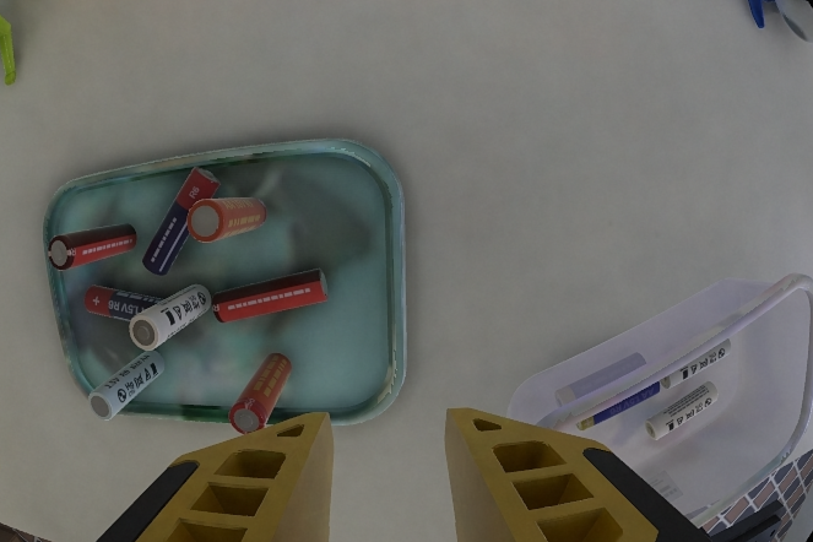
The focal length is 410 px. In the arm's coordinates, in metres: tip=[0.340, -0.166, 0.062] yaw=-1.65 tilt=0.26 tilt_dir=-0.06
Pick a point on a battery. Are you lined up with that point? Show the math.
Battery: at (259, 399)
Going straight down, the gripper lands at: (384, 323)
Error right in the picture ≈ -0.045 m
Error up in the picture ≈ -0.014 m
Picture right, in the arm's axes = (cos(yaw), sin(yaw)) = (cos(-1.65), sin(-1.65)) = (-0.079, -0.997)
Picture up, in the arm's axes = (-sin(yaw), cos(yaw)) = (0.997, -0.079)
Move = error right × picture right + error up × picture up = -0.045 × (-0.079, -0.997) + (-0.014) × (0.997, -0.079) = (-0.010, 0.046) m
Target = tip + move = (0.340, -0.166) + (-0.010, 0.046) = (0.330, -0.120) m
Distance to move = √((-0.010)² + 0.046²) = 0.047 m
Lined up (within 0.02 m)? 0.047 ≥ 0.02, so no
